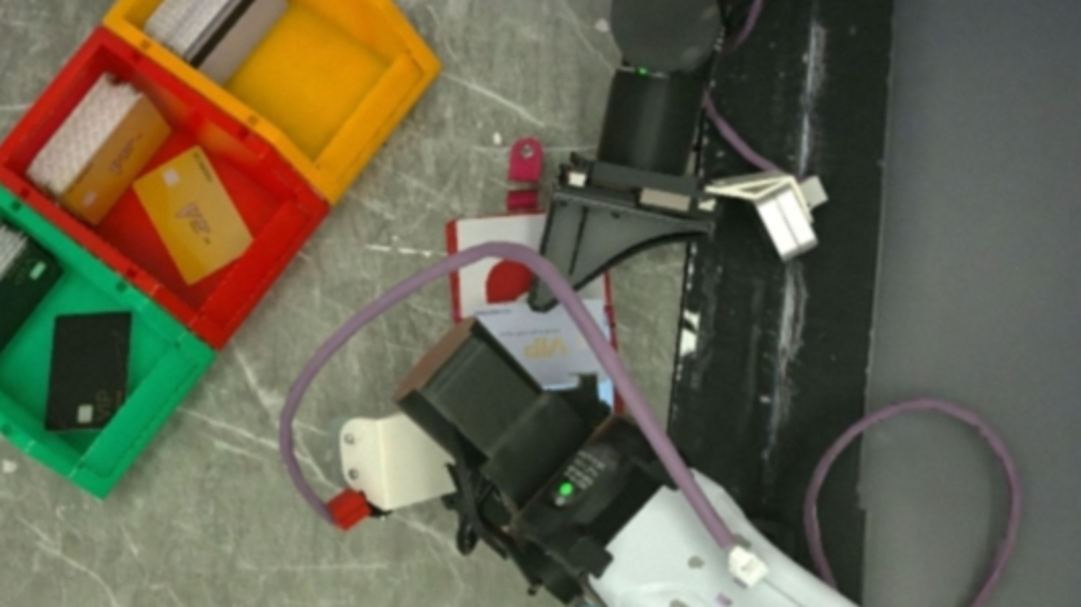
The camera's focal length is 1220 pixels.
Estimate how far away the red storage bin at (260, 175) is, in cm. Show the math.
True span ~ 18.6 cm
Opposite edges: (42, 94), (279, 274)
Apparent span = sqrt((279 - 42)**2 + (274 - 94)**2) = 298 px
Depth = focal length * true span / apparent span = 1220 * 18.6 / 298 = 76.1 cm
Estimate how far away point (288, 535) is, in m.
0.80
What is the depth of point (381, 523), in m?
0.79
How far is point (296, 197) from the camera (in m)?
0.79
